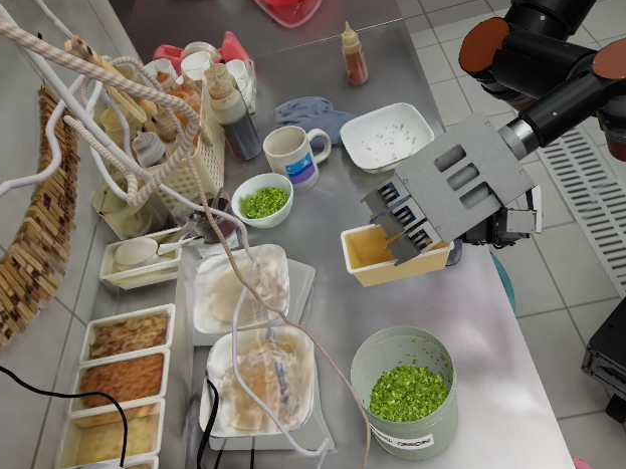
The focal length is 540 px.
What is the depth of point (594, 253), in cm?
166.5
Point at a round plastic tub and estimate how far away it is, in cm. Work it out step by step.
Location: (405, 418)
Opposite edges: (382, 329), (439, 452)
Size in pixels = √((439 - 382)² + (452 - 329)²) = 136 px
Actual size ≈ 15.7 cm
Distance = focal length × actual size / size in pixels = 540 × 15.7 / 136 = 62.3 cm
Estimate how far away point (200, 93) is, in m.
1.083
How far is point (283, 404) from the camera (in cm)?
67.5
